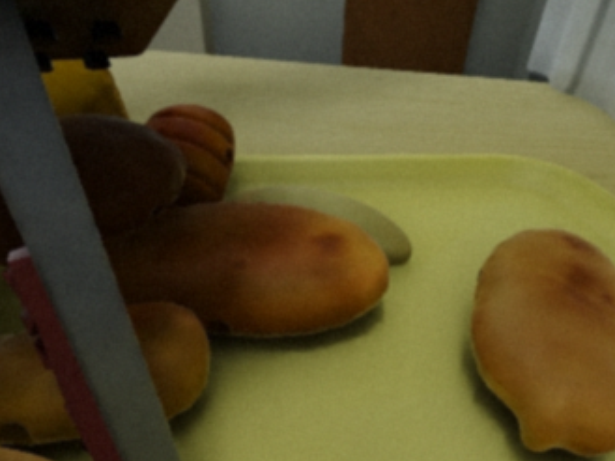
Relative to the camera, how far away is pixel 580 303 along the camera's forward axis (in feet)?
0.266

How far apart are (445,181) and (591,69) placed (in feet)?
0.820

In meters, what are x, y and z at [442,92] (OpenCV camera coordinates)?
(0.108, -0.105, 0.318)

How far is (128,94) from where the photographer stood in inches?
10.62

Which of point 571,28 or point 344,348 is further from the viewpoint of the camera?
point 571,28

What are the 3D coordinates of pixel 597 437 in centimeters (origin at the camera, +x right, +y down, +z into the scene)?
(5.1, 3.6, 6.4)

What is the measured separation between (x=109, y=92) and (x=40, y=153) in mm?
94

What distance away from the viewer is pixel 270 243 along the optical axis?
9.8 cm

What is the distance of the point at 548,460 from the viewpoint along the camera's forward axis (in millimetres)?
73

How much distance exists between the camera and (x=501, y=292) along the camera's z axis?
0.087 meters

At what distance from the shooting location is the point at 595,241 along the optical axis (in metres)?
0.139

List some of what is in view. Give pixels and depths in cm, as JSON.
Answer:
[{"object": "orange-brown oval food", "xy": [554, 383], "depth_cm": 6.8}]

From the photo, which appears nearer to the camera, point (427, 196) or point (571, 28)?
point (427, 196)

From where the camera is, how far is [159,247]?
99 millimetres

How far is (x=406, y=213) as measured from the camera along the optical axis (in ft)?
0.504

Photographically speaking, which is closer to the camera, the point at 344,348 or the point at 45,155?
the point at 45,155

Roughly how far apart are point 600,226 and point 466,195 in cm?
5.2
